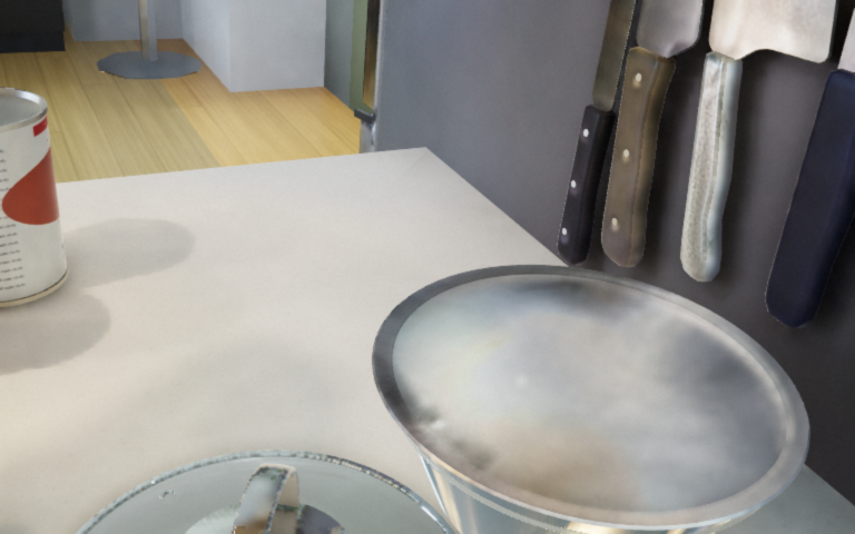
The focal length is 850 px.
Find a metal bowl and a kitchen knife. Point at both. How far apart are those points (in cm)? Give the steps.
Metal bowl: at (688, 447), depth ≈ 32.3 cm
Kitchen knife: at (582, 215), depth ≈ 55.7 cm
Gap in the image plane ≈ 10.3 cm
Depth gap = 55.7 − 32.3 = 23.4 cm
Distance = √(gap in the image plane² + depth gap²) = √(10.3² + 23.4²) = 25.6 cm
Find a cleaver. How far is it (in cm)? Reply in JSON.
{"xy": [807, 23], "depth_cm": 39.2}
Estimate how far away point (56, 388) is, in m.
0.448
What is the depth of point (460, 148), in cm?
74.5
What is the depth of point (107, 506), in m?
0.369
